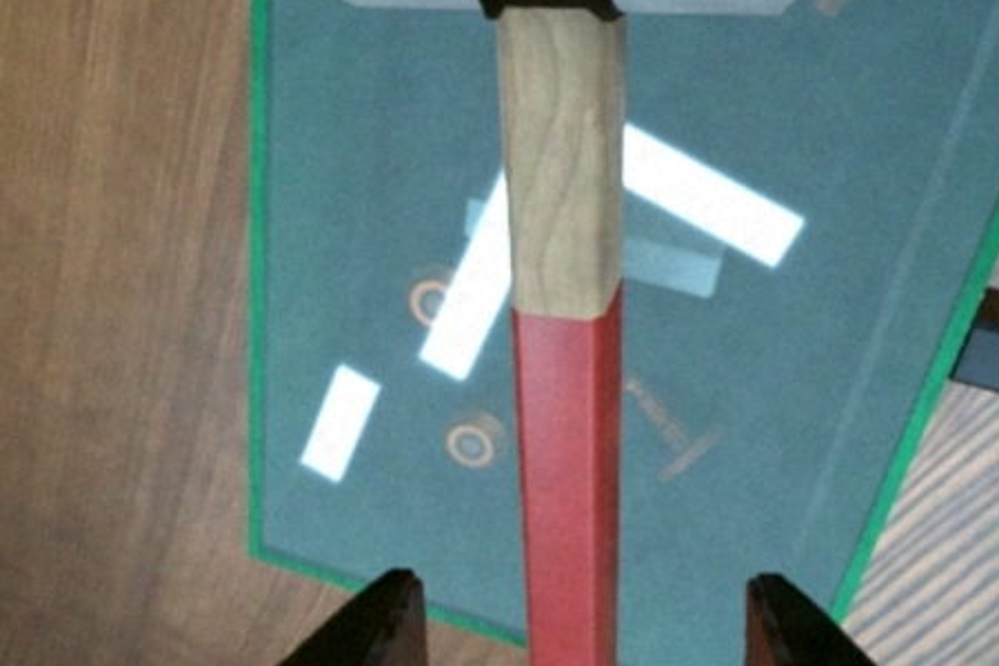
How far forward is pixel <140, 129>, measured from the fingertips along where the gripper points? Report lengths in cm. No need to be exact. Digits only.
22
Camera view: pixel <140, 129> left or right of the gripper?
left
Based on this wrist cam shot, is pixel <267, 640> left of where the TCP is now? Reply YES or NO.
YES.
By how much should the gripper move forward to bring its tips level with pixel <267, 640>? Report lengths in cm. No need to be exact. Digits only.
21
